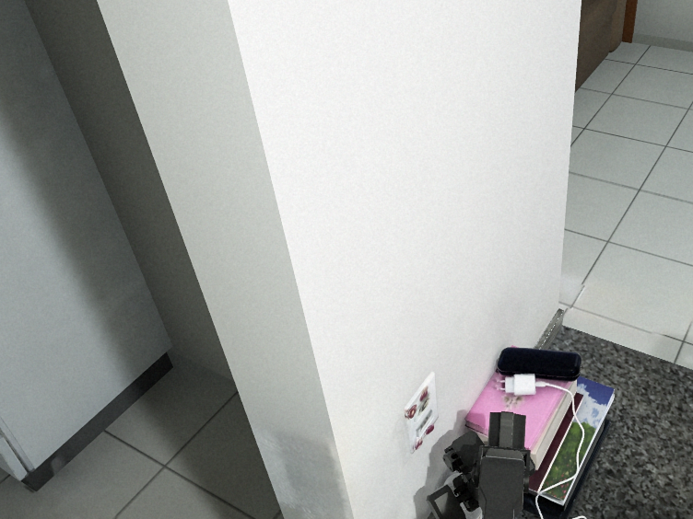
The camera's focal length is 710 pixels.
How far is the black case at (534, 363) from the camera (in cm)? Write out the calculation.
Physical span ~ 15.9 cm
Opposite edges: (498, 360), (581, 367)
Span in the image = sqrt((581 - 498)**2 + (367 - 360)**2) = 83 px
Distance = focal length * physical span / span in the image = 710 * 15.9 / 83 = 136.0 cm
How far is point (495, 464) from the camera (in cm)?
99.7
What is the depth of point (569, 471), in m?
1.338
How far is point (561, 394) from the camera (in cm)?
136.3
